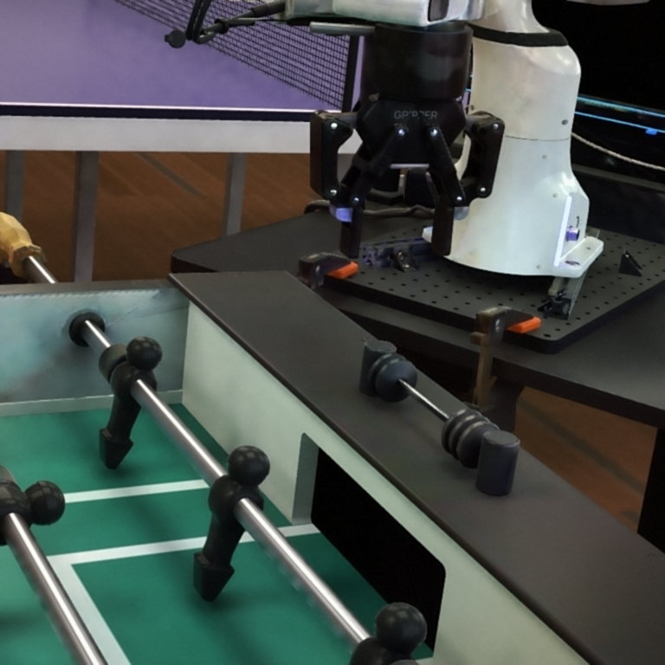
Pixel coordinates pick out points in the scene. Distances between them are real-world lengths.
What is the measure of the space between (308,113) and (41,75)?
0.497 m

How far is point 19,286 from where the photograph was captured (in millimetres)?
1200

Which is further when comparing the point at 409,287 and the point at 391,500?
the point at 409,287

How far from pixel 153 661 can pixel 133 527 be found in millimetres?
176

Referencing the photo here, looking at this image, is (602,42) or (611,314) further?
(602,42)

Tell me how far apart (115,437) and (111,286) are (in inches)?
6.47

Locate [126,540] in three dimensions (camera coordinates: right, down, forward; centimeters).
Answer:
(-14.8, 15.0, 103.4)

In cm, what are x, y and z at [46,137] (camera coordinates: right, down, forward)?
(-47.9, -32.7, 240.7)

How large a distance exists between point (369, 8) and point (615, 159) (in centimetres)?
99.5

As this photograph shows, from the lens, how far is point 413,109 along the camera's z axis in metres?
1.007

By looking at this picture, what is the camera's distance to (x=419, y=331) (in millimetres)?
1418

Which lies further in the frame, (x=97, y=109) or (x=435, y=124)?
(x=97, y=109)

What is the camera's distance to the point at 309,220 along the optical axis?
1766mm

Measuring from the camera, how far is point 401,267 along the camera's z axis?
1.551m

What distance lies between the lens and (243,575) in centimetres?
100.6

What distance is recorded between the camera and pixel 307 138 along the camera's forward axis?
2607 millimetres

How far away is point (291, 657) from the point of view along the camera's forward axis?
0.914m
